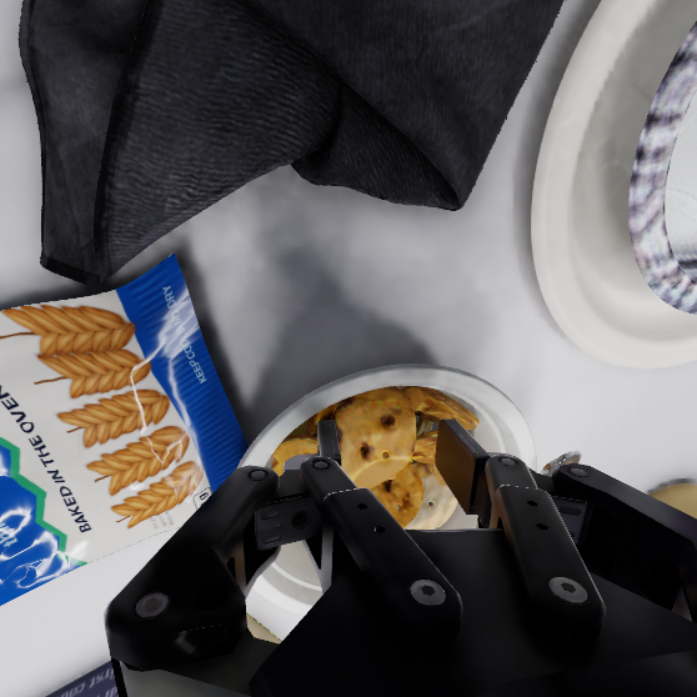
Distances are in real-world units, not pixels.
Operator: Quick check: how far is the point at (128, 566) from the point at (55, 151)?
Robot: About 23 centimeters.
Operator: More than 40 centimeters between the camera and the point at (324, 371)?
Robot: No.
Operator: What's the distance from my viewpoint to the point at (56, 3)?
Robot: About 14 centimeters.
